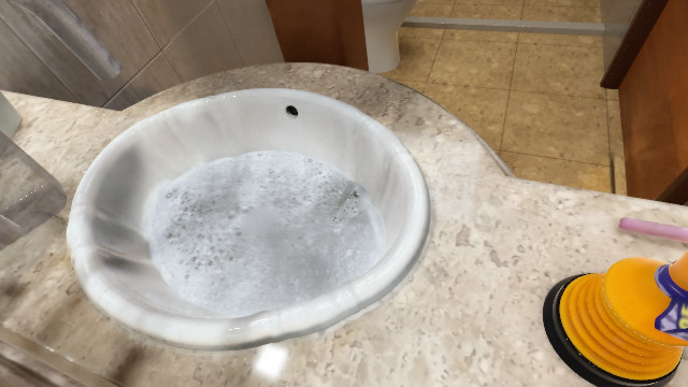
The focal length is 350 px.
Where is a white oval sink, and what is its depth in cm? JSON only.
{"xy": [125, 178], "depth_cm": 53.2}
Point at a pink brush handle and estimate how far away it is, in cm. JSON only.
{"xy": [669, 233], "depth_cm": 31.9}
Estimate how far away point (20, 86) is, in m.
0.831
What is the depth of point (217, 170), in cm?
59.2
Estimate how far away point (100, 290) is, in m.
0.376
